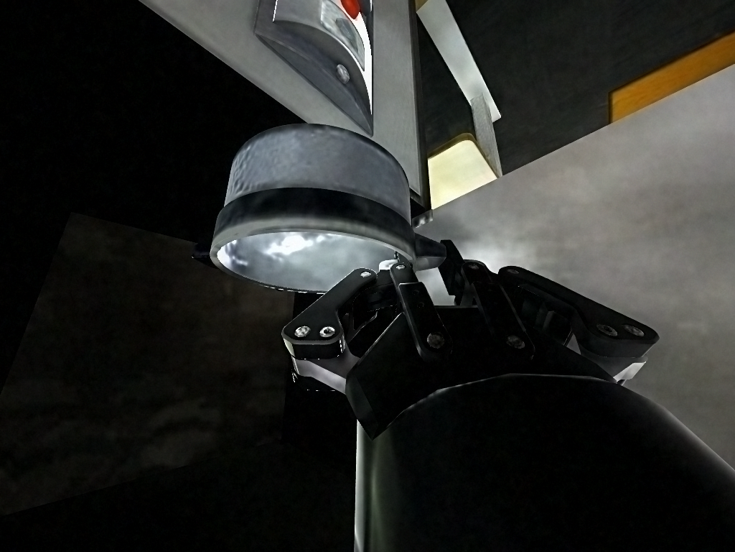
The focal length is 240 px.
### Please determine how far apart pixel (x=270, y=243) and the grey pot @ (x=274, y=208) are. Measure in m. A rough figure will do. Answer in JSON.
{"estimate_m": 0.10}

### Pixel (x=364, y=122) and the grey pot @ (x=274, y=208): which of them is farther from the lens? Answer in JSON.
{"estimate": "pixel (x=364, y=122)"}

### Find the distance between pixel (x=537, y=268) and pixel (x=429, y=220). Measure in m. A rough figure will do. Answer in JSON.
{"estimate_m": 0.11}

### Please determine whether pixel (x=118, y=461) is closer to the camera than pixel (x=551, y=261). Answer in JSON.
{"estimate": false}

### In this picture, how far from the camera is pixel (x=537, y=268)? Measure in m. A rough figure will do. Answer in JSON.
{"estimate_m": 0.17}

